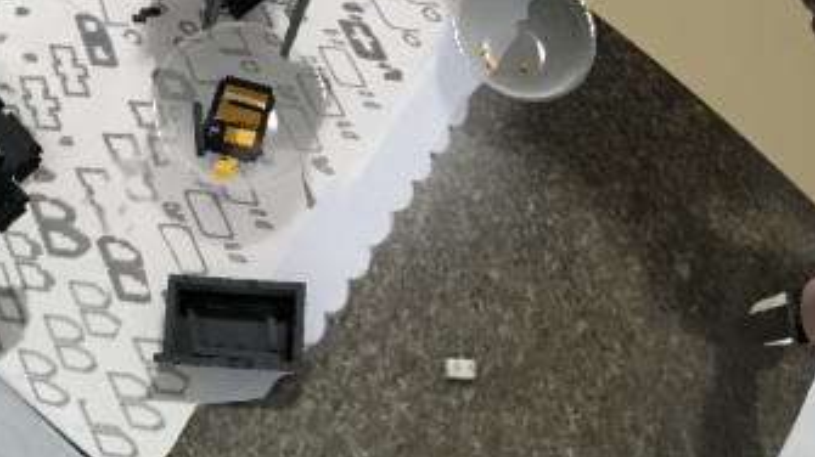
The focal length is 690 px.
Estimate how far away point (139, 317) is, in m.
0.558
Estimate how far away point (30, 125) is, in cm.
60.9
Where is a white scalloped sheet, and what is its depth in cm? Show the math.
Position in the image: (400, 151)
Edge pixels: (352, 164), (410, 202)
Apparent span = √((410 − 352)² + (202 − 164)²) = 69 px
Real span ≈ 6.3 cm
Distance = focal length × real span ÷ apparent span = 690 × 6.3 ÷ 69 = 63.0 cm
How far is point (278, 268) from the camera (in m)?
0.585
